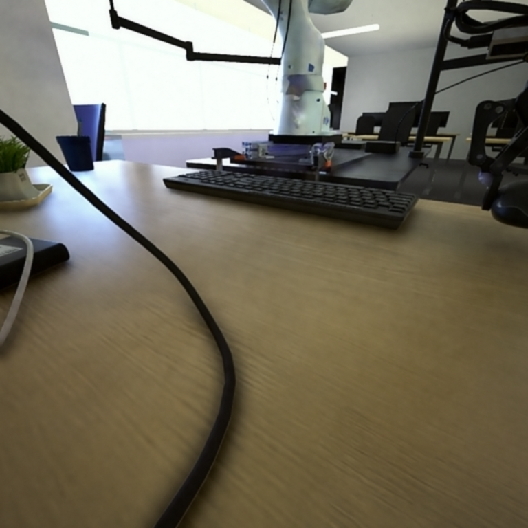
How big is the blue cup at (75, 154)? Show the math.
True span: about 8.7 cm
Endpoints: (73, 135), (77, 171)
Span in pixels = sqrt((77 - 73)^2 + (171 - 135)^2) = 36 px
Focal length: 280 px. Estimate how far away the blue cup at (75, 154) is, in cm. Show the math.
Depth = focal length * true span / span in pixels = 280 * 8.7 / 36 = 67.7 cm
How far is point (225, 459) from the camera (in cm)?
10.5
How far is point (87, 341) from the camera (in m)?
0.162
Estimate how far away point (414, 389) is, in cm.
13.4
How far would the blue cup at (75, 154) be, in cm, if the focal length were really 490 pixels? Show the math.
Depth = focal length * true span / span in pixels = 490 * 8.7 / 36 = 118.4 cm
